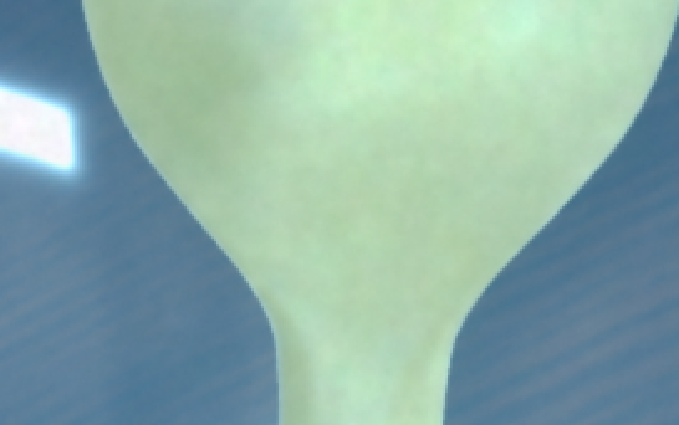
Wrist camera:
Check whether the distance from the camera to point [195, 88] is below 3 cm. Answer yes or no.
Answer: no
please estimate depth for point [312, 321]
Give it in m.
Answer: approx. 0.07 m
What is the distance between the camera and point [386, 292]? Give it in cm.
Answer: approx. 7 cm
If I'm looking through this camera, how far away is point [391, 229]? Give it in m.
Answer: approx. 0.07 m
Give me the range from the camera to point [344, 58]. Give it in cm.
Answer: approx. 6 cm
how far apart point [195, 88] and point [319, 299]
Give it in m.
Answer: approx. 0.02 m
